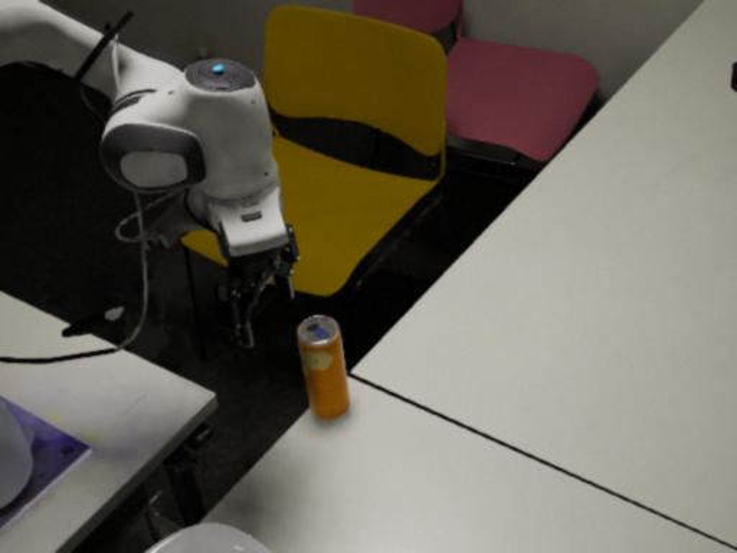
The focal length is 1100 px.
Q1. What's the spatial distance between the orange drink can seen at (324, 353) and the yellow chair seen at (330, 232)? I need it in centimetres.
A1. About 91 centimetres.

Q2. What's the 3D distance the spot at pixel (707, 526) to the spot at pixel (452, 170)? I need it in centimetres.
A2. About 200 centimetres.

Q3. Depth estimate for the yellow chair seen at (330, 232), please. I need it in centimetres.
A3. About 234 centimetres.

